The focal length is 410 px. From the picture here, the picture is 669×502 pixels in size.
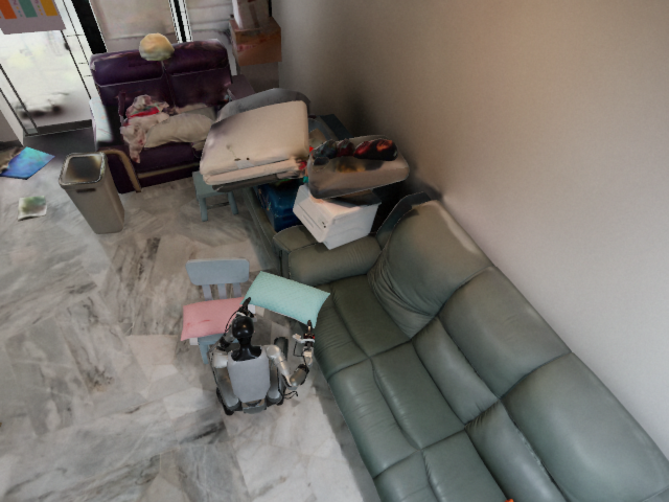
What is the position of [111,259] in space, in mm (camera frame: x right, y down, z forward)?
(-1751, 70, 3188)

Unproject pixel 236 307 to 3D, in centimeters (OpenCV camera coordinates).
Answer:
(-61.6, 35.9, 256.2)

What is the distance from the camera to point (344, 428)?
98.50 inches

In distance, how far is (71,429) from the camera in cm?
239.3

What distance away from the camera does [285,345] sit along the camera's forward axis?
8.108ft

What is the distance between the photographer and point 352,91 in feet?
10.20

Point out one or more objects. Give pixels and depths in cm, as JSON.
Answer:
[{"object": "tall grey bin", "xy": [100, 214], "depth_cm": 317.2}, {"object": "blue chair", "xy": [238, 267], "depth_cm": 249.8}, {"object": "storage box", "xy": [348, 213], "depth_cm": 243.1}]

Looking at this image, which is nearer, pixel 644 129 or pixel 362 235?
pixel 644 129

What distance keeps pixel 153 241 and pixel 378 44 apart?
2.29 meters

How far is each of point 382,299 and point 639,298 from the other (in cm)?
133.5

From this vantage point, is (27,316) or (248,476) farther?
(27,316)

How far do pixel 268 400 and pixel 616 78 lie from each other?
2.17 meters

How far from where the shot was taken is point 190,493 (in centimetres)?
223.0

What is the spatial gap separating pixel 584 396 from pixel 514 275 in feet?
2.17

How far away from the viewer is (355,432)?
6.886 ft

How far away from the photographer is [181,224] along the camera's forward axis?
347.4cm

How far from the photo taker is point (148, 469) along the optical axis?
229.0cm

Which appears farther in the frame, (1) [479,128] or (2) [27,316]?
(2) [27,316]
